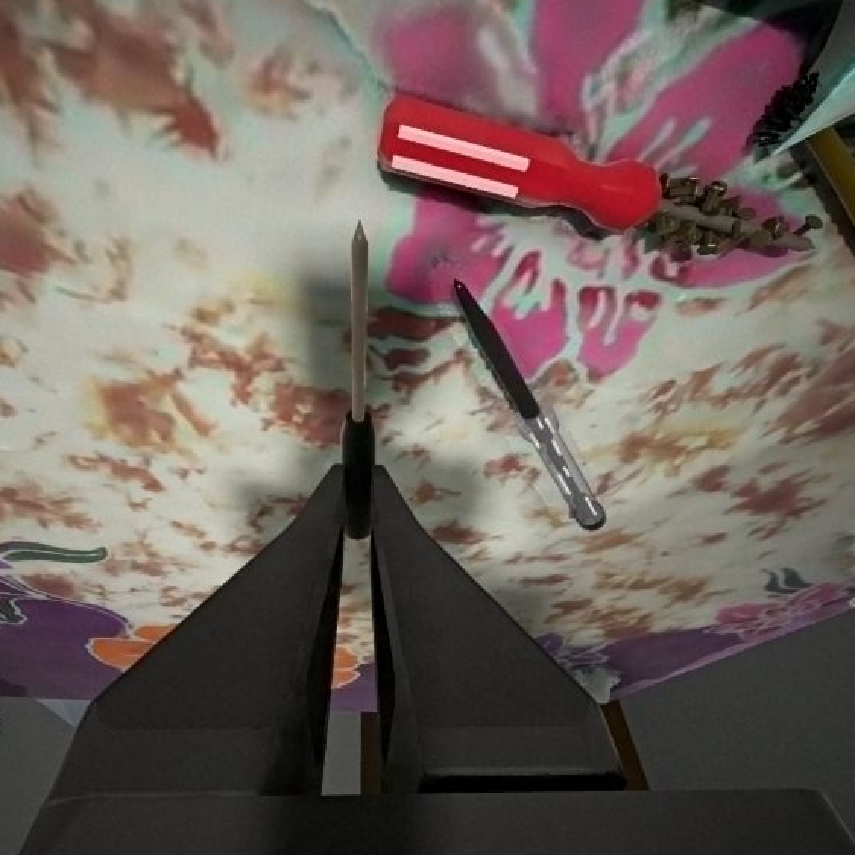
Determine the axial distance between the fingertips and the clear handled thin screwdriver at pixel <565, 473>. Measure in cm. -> 3.2 cm.
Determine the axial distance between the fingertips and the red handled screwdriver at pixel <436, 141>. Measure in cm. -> 1.4 cm.
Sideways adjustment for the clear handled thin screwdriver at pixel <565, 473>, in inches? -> Right: 2.9 in.
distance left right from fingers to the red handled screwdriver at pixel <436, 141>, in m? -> Right: 0.017 m.
